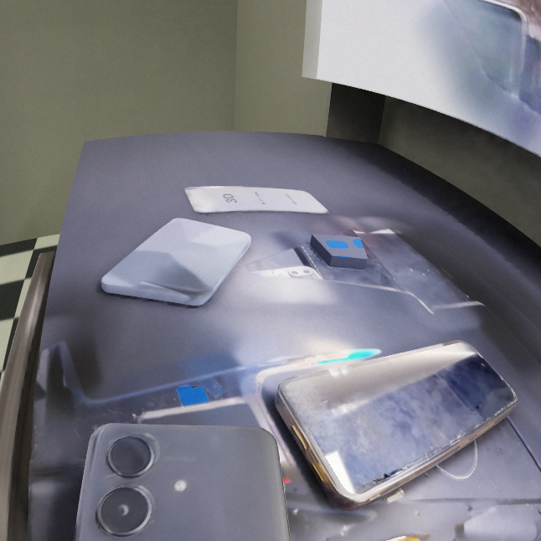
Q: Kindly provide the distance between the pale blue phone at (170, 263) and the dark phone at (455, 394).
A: Around 22.7 centimeters
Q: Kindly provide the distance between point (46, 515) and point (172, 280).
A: Around 18.3 centimeters
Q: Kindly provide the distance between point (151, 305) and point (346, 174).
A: Around 46.4 centimeters
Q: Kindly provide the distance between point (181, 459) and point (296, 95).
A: Around 150.0 centimeters
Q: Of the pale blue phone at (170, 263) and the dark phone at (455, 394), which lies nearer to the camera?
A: The dark phone
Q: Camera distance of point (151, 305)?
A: Around 25.8 centimeters
